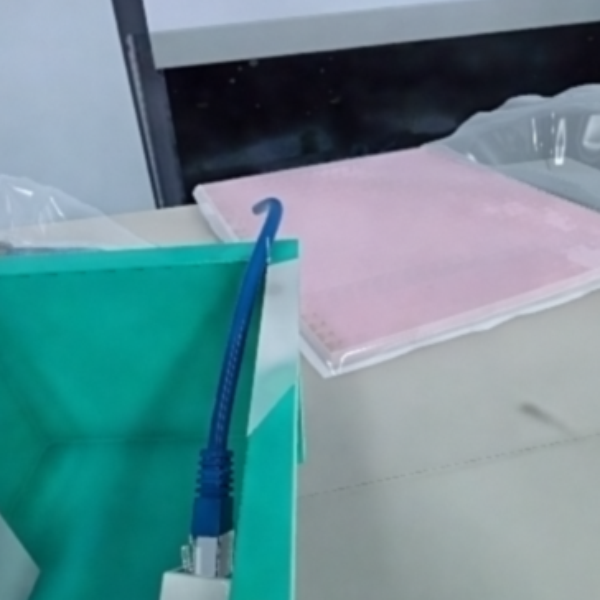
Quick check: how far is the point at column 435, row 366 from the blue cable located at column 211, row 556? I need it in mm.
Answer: 214
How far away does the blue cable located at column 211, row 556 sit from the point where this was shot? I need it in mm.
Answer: 113
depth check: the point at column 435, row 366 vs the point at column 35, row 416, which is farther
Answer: point at column 435, row 366
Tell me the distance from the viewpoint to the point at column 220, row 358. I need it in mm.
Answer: 174
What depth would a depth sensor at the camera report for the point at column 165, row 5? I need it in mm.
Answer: 661
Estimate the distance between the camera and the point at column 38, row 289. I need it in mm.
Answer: 161
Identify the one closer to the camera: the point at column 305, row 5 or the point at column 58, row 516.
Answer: point at column 58, row 516
